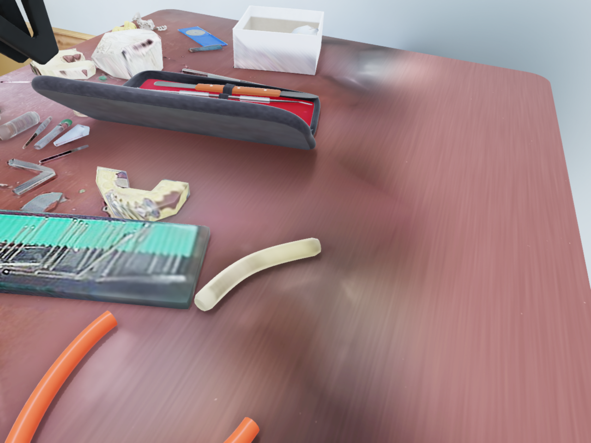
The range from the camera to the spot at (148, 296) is 23.6 centimetres.
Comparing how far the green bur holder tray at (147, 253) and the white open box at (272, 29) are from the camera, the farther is the white open box.
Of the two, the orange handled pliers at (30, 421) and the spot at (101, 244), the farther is the spot at (101, 244).
